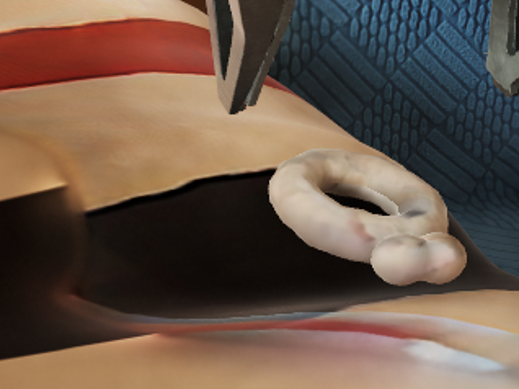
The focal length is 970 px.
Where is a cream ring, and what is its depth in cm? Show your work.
Location: (420, 257)
Edge pixels: (277, 169), (466, 258)
Span in pixels = √((466 - 277)² + (258 - 169)²) = 209 px
Physical span ≈ 6.9 cm
Distance = focal length × physical span / span in pixels = 970 × 6.9 / 209 = 32.0 cm
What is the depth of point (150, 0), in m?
0.599
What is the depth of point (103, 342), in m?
0.291
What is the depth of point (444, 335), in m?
0.271
